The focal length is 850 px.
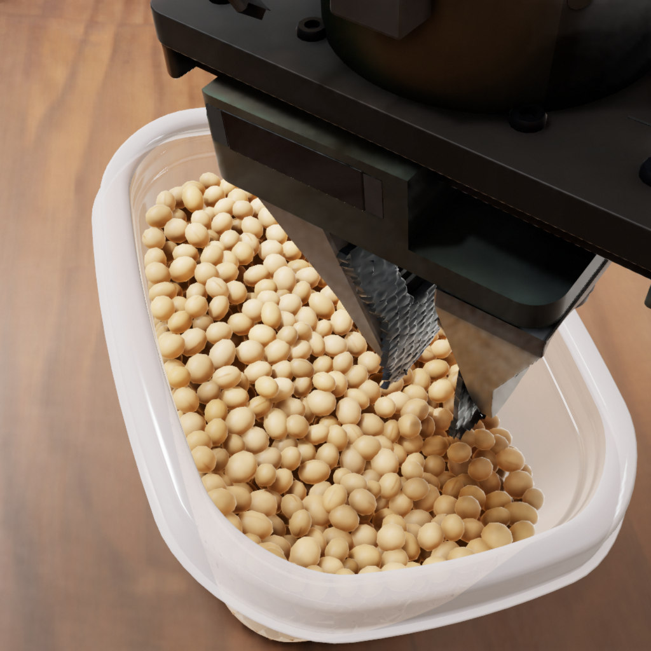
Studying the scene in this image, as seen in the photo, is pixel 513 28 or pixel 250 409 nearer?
pixel 513 28

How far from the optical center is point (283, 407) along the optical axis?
22.1cm

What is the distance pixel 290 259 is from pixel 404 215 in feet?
0.40

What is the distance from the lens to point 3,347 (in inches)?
10.93

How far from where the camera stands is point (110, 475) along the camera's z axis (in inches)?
10.06

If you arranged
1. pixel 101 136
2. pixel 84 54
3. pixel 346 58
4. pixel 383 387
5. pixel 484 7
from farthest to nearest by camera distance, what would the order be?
pixel 84 54, pixel 101 136, pixel 383 387, pixel 346 58, pixel 484 7

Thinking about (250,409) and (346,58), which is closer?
(346,58)

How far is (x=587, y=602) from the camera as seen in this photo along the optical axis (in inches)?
10.12

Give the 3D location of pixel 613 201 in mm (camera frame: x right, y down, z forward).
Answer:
(37, -16, 109)

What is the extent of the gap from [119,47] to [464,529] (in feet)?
0.94

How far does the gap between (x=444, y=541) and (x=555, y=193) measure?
0.12m

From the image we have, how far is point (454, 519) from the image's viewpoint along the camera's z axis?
207mm

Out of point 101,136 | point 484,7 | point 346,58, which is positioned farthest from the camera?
point 101,136

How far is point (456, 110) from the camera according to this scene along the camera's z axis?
12.3cm

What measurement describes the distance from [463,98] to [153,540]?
0.17 meters

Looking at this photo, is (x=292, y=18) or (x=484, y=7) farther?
(x=292, y=18)

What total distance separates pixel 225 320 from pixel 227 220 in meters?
0.03

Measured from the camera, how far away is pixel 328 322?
237 millimetres

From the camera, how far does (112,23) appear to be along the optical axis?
1.330ft

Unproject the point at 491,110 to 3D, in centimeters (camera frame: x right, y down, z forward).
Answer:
(2.4, -3.1, 12.1)

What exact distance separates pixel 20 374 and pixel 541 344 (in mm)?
193

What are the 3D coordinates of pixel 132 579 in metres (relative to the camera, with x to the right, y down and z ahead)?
(-0.054, 0.071, 0.237)

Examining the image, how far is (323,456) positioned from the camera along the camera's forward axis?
0.719 ft
